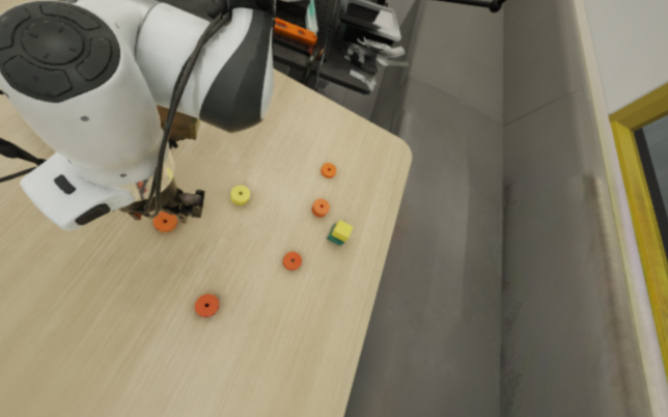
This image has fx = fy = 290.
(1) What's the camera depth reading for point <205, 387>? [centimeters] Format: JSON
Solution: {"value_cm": 47.5}
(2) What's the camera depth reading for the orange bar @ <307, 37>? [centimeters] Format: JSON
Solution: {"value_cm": 81.0}
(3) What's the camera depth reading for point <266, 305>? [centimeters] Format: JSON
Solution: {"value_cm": 54.4}
